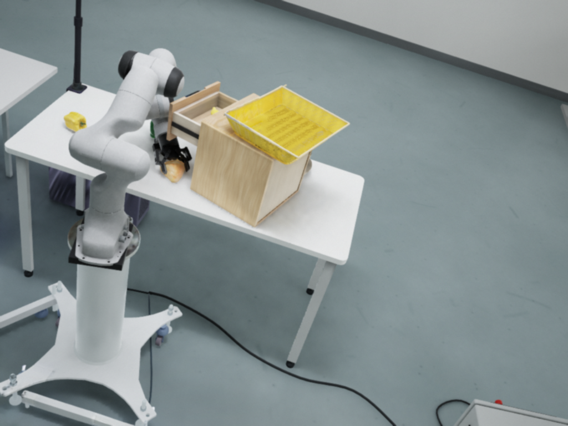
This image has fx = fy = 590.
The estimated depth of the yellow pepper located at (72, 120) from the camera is 8ft.
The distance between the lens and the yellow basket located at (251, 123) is 7ft.
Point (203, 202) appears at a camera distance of 8ft.
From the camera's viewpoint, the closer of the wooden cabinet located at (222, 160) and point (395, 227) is the wooden cabinet located at (222, 160).
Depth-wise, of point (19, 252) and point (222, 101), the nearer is point (222, 101).
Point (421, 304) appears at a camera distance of 11ft.
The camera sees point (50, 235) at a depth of 10ft.
